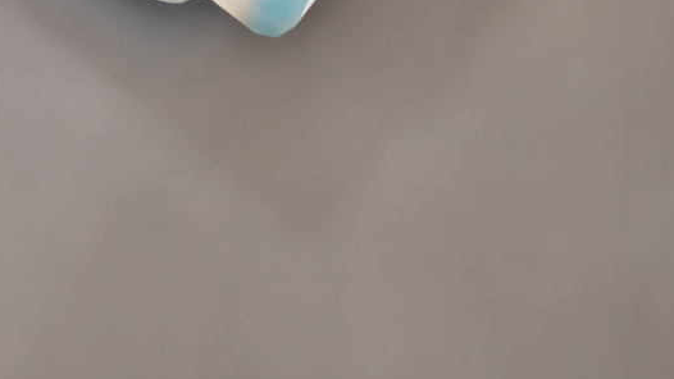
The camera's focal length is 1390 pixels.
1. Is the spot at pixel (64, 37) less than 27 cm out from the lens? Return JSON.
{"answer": true}
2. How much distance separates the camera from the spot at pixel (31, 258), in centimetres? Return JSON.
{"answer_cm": 16.9}
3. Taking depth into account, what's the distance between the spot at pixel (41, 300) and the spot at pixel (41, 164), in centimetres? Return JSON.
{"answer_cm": 1.7}
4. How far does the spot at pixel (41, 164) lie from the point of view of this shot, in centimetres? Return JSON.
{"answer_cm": 17.1}
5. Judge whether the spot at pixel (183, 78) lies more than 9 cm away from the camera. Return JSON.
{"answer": true}
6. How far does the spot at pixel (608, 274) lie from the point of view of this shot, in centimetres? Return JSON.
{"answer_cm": 17.8}
